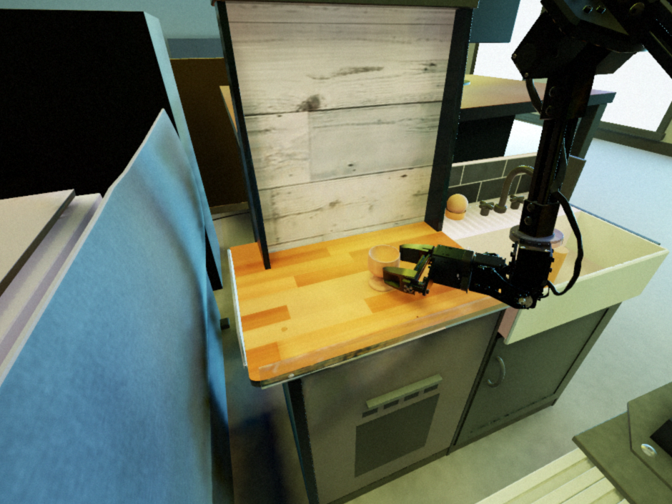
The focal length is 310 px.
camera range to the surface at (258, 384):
14.0 inches
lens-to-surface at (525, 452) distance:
30.4 inches
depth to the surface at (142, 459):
9.0 inches
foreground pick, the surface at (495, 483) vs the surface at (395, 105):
the surface at (395, 105)
